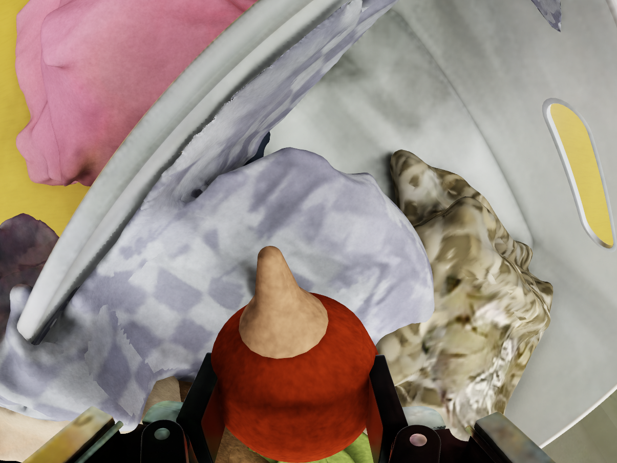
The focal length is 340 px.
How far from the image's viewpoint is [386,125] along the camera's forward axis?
0.721ft

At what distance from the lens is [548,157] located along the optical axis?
155 millimetres

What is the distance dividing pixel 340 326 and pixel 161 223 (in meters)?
0.077

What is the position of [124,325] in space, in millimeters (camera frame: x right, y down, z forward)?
(-83, 42, 132)

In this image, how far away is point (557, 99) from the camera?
0.370 feet

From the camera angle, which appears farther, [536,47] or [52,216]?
[52,216]

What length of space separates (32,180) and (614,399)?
2.134ft

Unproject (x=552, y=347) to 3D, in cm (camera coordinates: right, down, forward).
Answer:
(19.6, 9.3, 20.8)

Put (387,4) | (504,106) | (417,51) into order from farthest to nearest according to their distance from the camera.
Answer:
1. (417,51)
2. (504,106)
3. (387,4)

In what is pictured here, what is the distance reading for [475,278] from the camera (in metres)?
0.166

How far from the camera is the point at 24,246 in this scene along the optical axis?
0.134 meters

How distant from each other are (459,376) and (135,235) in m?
0.177

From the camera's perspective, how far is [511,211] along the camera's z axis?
25.7cm

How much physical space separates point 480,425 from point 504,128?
0.184 meters

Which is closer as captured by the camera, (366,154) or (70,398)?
(70,398)

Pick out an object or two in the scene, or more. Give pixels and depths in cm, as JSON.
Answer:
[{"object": "turnip plushie", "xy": [285, 348], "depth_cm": 9.0}]

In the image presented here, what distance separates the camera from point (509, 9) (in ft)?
0.319

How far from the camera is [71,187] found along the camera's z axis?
0.733 ft
